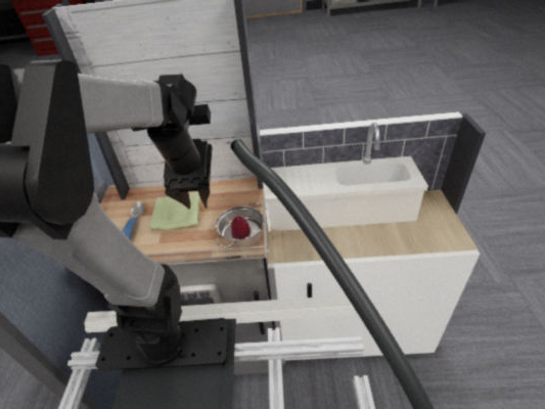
Question: How much more distant than the dark red rounded cone at pixel [238, 231] is the spoon at pixel [139, 206]?
Answer: approx. 4in

Question: What's the distance to the point at [18, 333] from the camera position?
Answer: approx. 24in

Question: Any idea how far the silver metal pan at pixel [253, 216] is from the point at [291, 324]?
Answer: approx. 15in

Question: Camera distance of the point at [518, 294]?
Answer: approx. 50in

